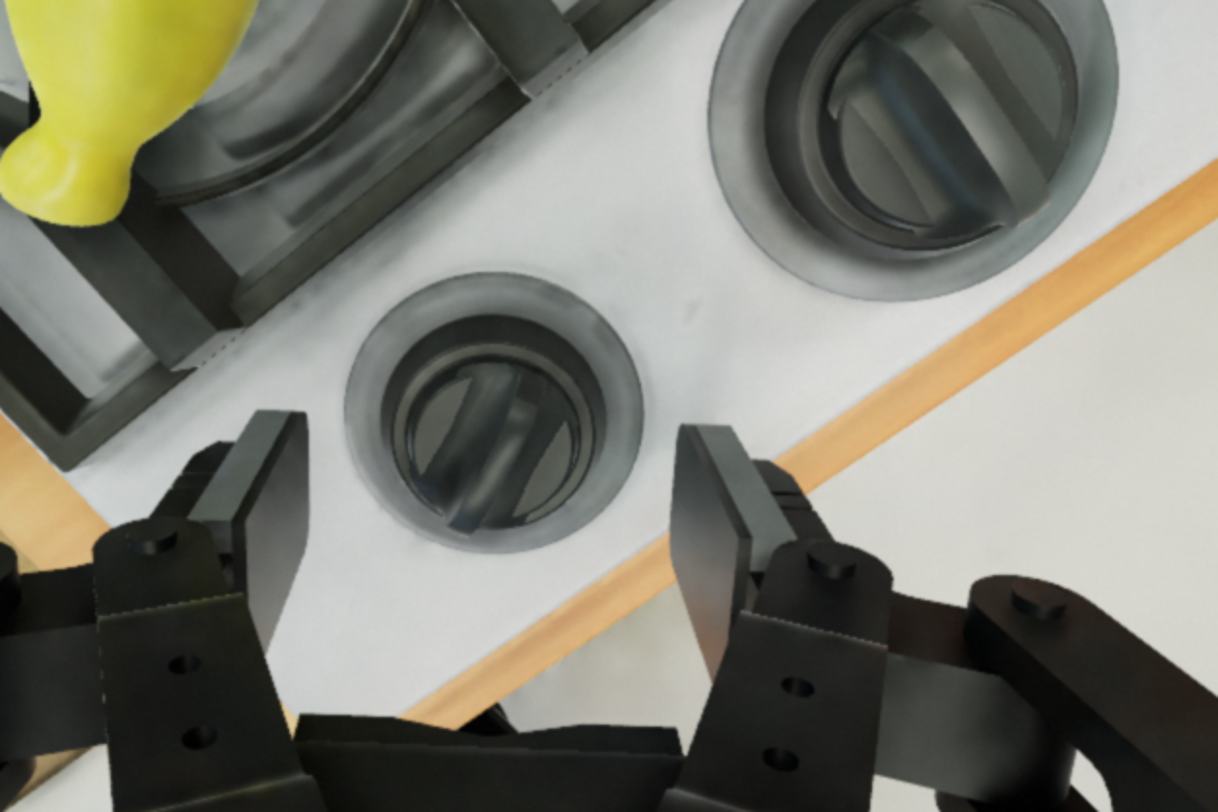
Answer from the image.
the stove knob located at (476, 420) real width = 4 cm
estimated depth of the stove knob located at (476, 420) = 16 cm
